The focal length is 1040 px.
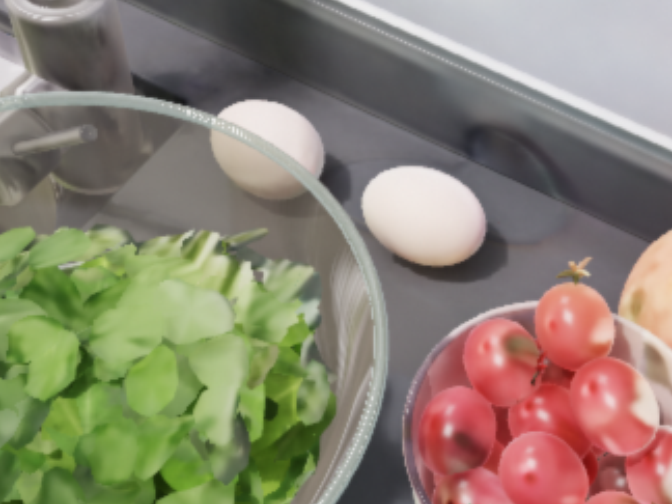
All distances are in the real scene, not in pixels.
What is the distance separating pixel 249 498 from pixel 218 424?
3.9cm

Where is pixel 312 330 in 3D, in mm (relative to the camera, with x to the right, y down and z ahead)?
(-8, 28, 367)

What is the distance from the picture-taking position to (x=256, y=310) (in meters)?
0.366

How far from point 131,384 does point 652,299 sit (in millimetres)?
193

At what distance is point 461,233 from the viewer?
0.442 m

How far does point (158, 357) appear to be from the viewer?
31.8 cm

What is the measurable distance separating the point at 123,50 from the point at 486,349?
22.7 cm

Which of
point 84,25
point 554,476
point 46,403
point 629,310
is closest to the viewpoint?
point 46,403

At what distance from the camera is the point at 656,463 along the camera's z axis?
1.135 feet

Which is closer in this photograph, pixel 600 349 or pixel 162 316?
pixel 162 316

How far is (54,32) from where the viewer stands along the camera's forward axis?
450mm

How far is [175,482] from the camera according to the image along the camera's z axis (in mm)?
327

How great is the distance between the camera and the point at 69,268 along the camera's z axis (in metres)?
0.410

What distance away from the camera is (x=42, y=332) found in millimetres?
318

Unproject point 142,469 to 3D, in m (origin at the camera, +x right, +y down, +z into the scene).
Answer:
(-0.056, 0.064, 0.311)

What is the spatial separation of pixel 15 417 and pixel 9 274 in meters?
0.064

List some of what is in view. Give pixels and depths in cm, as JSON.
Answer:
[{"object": "cherry tomato", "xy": [505, 370], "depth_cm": 35.8}, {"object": "greens", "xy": [79, 430], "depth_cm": 33.2}]

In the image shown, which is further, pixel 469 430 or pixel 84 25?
pixel 84 25
